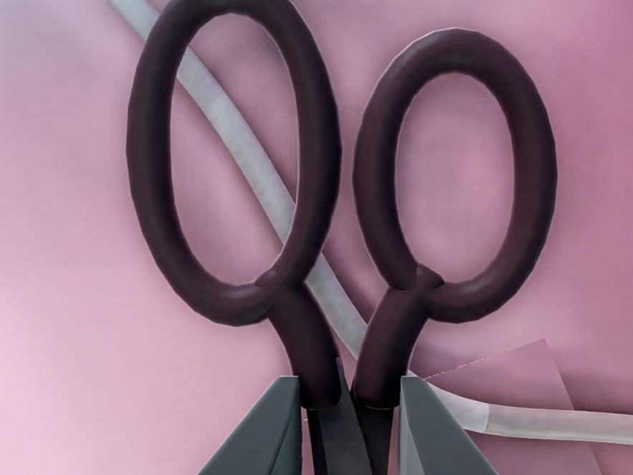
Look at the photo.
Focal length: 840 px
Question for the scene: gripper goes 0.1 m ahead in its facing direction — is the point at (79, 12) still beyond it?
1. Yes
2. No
2.
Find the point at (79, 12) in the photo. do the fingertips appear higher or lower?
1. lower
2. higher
1.
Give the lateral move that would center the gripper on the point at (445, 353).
right by 0.016 m
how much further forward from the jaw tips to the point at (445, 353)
0.022 m
